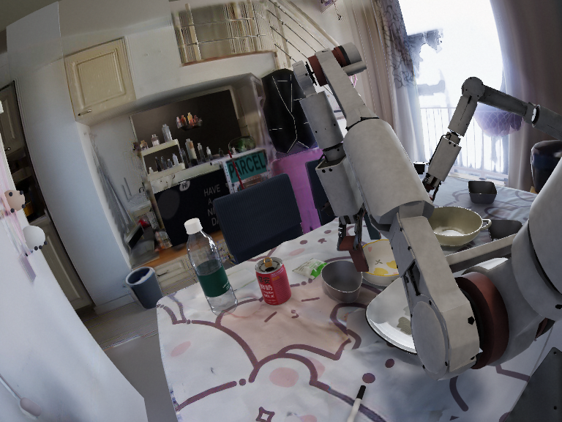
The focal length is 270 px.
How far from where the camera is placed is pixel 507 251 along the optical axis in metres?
0.173

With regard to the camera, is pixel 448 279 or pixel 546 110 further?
pixel 546 110

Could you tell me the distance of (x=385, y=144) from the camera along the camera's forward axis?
0.698 feet

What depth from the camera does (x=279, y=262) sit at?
0.571 m

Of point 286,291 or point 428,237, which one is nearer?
point 428,237

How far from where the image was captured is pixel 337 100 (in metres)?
0.321

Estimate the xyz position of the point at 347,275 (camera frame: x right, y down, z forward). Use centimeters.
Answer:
(15.1, 14.4, 59.4)

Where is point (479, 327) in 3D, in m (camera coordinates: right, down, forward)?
(0.120, 0.070, 0.125)

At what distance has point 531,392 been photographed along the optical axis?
39.4cm

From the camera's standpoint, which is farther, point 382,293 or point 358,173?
point 382,293

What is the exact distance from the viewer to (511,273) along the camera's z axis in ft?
0.377

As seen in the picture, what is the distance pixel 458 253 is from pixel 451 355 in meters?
0.075

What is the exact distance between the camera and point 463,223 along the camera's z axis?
2.103ft

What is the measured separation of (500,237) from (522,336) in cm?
62.0

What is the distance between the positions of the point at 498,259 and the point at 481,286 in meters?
0.034

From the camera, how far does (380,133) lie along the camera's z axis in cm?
22.1

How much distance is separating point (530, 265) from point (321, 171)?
0.306 meters
